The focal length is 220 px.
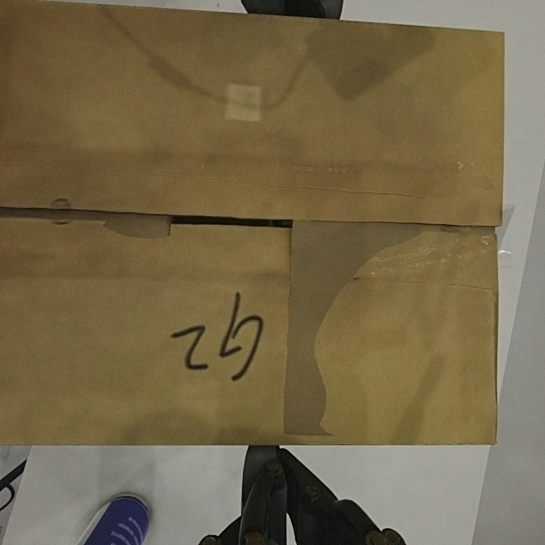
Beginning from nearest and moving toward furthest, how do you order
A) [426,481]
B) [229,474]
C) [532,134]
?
[229,474] < [426,481] < [532,134]

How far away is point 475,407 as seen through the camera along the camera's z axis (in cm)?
11.7

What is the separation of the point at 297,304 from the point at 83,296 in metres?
0.114

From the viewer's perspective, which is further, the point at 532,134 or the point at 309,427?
the point at 532,134

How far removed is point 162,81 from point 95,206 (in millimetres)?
78

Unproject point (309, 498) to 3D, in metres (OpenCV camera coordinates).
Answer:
(0.017, 0.103, 0.098)

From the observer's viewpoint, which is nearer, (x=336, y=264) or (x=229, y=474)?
(x=336, y=264)

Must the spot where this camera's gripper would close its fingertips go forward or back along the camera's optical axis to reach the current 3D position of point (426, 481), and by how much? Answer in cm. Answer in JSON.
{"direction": "forward", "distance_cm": 15.0}

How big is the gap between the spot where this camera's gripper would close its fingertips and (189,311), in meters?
0.121

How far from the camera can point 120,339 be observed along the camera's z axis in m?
0.113

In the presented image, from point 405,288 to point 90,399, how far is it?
0.580ft

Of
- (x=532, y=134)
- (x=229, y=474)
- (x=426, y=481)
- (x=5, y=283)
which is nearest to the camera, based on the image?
(x=5, y=283)

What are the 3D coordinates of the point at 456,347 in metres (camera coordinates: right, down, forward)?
(0.101, 0.041, 0.118)

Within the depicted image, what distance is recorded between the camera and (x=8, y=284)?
112mm

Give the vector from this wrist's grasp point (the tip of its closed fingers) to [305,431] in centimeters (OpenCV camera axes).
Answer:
(1.1, -4.0, -3.7)

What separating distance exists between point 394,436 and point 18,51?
0.954 ft

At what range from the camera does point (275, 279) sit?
0.119m

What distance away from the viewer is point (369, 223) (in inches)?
4.78

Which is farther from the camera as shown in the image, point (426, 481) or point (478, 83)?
point (426, 481)

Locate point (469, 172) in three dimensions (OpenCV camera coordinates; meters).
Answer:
(0.112, -0.057, 0.122)

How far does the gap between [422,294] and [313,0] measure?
0.183 metres

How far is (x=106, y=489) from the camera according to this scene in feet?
0.869

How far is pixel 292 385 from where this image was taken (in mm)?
114

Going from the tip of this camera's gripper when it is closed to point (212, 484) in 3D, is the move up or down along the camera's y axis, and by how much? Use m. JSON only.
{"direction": "down", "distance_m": 0.147}

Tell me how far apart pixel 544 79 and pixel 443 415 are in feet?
1.816

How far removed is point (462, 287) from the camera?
12.0 centimetres

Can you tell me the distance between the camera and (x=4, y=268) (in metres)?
0.113
